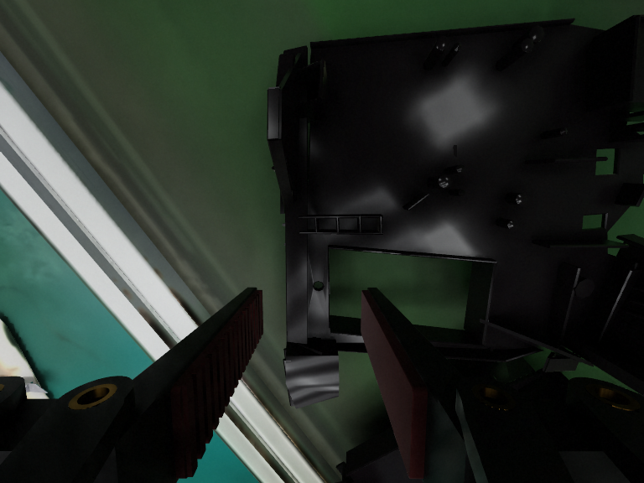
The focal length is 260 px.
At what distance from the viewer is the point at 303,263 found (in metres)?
0.129

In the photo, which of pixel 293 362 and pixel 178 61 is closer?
pixel 293 362

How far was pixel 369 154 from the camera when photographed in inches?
4.67

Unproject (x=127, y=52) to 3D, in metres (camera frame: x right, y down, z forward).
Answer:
(-0.115, -0.112, 0.151)

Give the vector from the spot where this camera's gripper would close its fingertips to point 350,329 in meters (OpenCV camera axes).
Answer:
(0.020, 0.014, 0.016)

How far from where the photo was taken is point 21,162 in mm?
155

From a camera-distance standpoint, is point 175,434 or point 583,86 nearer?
point 175,434

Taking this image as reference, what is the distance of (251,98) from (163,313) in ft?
0.487

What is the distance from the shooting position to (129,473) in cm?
4.1

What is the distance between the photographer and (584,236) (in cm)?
11.8

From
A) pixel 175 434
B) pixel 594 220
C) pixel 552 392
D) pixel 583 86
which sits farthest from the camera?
pixel 594 220

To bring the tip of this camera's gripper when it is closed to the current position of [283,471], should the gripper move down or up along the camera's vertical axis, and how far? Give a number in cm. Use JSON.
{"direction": "down", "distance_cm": 15.1}

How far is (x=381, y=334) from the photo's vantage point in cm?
8.0

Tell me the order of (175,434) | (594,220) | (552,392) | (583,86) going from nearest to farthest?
(175,434)
(583,86)
(552,392)
(594,220)

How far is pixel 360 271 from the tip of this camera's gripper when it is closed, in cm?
6.5

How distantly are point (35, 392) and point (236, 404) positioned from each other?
189 mm

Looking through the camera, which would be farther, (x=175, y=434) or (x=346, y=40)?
(x=346, y=40)

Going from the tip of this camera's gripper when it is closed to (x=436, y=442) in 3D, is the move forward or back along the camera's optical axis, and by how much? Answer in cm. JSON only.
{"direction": "back", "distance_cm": 7.4}

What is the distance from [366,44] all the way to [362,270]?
126mm

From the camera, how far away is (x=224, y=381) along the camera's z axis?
0.075 meters

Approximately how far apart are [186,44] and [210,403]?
7.30 inches

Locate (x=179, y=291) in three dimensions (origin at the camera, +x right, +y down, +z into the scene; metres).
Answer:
(-0.096, 0.034, 0.174)

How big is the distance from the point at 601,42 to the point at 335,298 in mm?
176

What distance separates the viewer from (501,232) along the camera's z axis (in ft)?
0.383

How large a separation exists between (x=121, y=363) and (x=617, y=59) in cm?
35.5

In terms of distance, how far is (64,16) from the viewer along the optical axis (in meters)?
0.148

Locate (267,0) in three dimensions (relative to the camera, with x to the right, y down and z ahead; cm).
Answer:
(-3.1, -13.6, 14.5)
